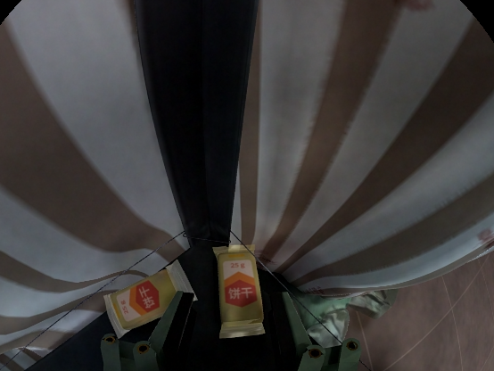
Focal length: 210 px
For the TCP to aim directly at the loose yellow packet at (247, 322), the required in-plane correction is 1.2cm to the right and 3.6cm down.
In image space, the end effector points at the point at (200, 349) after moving down.
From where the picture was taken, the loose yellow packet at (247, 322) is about 16.0cm away.
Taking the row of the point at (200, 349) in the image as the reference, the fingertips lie above it.
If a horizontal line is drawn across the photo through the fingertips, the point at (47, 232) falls above it.
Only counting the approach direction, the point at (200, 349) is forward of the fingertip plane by 0.9cm.
